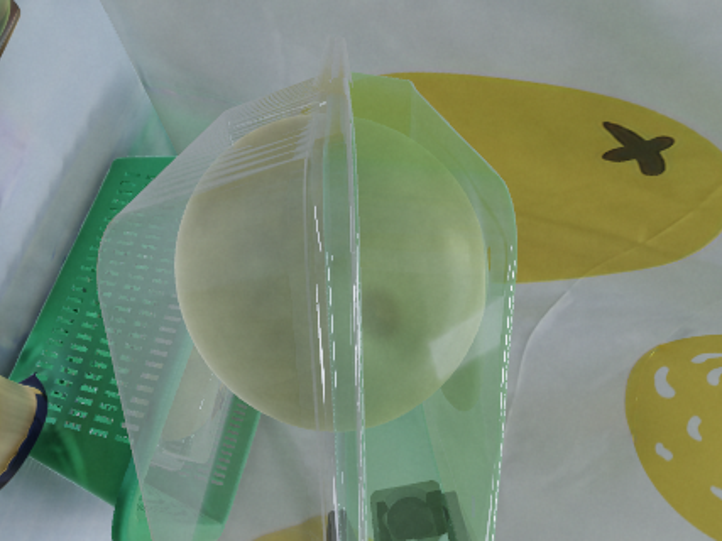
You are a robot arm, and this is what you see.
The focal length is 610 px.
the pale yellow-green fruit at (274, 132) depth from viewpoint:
126 mm
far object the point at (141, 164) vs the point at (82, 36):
the point at (141, 164)
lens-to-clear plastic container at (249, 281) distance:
91 mm
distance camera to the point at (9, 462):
303 mm
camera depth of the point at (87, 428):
332 mm
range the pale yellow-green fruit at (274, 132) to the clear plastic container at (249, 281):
46 mm
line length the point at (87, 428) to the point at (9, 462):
40 mm
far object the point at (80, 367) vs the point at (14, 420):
the point at (80, 367)
